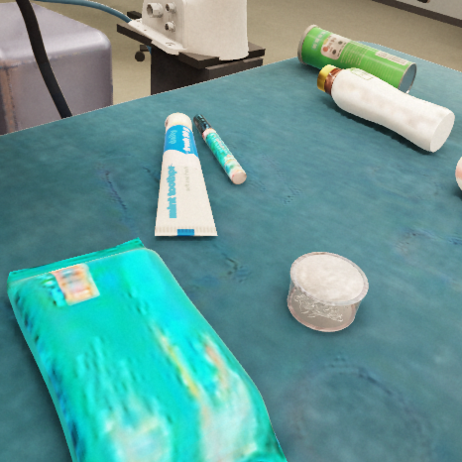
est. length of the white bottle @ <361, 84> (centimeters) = 20
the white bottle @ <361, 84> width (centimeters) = 5
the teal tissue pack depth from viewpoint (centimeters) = 24
